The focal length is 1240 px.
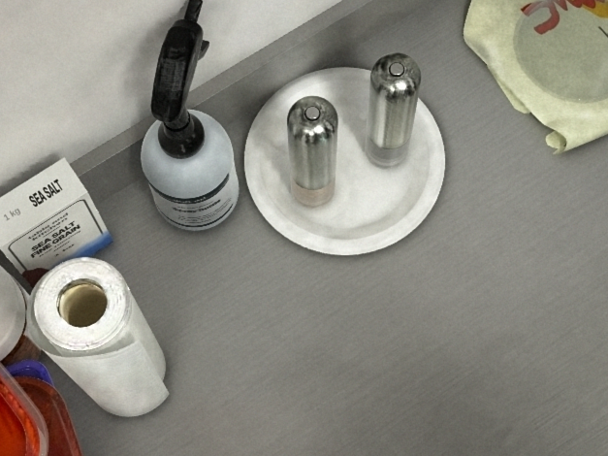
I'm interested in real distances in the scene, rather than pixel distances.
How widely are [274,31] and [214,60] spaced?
0.08 metres

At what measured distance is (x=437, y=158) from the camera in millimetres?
1394

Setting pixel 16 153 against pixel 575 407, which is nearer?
pixel 16 153

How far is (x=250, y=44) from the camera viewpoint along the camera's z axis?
4.344 ft

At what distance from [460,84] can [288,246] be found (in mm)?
278

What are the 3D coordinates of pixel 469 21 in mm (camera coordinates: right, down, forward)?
(194, -241, 1458)

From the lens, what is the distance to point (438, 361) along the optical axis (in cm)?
134.2

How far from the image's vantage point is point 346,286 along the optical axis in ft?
4.49

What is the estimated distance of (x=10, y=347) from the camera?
4.095 ft

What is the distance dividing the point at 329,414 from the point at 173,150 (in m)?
0.33

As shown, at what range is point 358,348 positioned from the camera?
1347 mm

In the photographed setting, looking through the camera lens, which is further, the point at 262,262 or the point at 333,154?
the point at 262,262

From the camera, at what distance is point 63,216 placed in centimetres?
124.2

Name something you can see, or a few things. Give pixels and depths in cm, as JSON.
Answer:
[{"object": "white salt carton", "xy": [42, 227], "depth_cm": 123.2}, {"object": "spray bottle", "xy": [207, 162], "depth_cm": 125.4}, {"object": "white paper towel roll", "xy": [119, 349], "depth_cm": 107.0}]

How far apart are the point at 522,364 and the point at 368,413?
0.569 feet

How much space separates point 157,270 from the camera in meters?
1.38

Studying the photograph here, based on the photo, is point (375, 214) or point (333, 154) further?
point (375, 214)

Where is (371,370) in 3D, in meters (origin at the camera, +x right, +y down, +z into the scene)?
(0.073, 0.153, 1.339)
